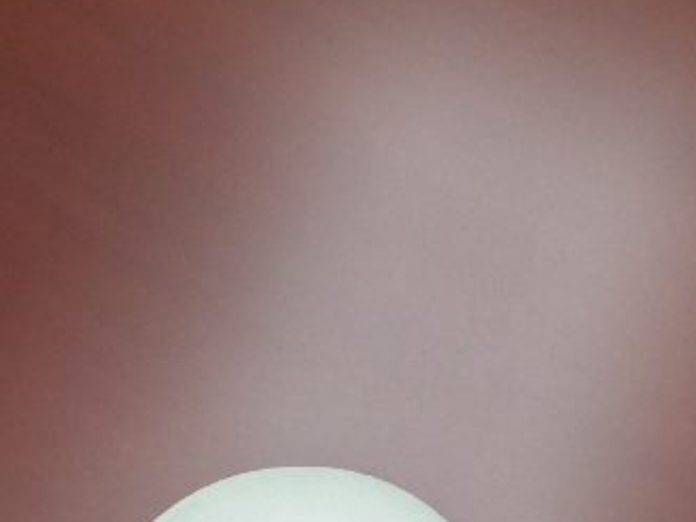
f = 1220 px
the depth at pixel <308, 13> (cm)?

19.7 centimetres.

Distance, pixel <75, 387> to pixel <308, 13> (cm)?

approx 6.9 centimetres

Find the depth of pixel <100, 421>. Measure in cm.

It's about 18.1 centimetres away.

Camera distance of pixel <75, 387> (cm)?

I'd estimate 18.3 centimetres.

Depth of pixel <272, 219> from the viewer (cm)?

The depth is 18.9 centimetres.

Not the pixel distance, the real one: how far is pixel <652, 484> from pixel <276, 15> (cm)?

My estimate is 9.3 centimetres.

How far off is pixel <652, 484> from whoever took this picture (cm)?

About 17.9 centimetres.

